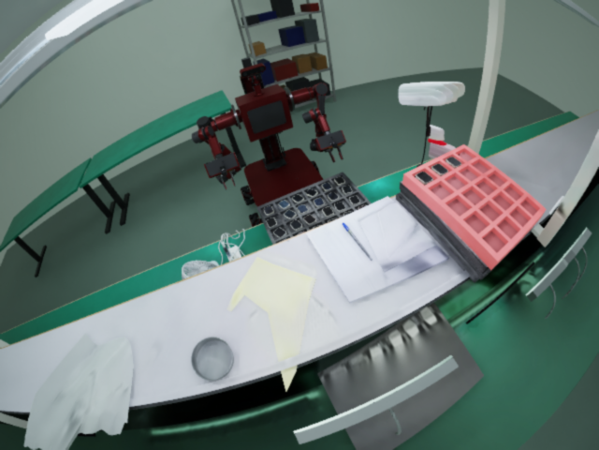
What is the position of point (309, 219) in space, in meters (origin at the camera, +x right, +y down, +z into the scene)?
(0.039, -0.021, 1.051)

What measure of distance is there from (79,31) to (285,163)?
5.965 feet

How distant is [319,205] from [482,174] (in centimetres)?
64.7

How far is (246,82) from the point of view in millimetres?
1606

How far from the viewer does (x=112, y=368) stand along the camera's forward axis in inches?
21.28

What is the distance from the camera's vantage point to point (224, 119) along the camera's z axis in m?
1.519

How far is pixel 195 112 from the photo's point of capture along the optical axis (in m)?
2.379

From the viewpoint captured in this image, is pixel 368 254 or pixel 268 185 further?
pixel 268 185

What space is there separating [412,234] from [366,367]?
1.362 feet

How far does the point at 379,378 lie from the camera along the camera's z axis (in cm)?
66.4

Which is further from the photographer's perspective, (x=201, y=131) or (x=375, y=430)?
(x=201, y=131)

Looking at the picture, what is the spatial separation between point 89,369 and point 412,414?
0.976m

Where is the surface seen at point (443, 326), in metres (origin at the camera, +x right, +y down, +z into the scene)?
(0.464, 0.328, 0.719)

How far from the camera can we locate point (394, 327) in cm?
75.6

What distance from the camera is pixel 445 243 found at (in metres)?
0.648

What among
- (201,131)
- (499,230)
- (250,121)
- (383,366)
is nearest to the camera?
(499,230)

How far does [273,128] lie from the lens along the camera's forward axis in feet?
5.368
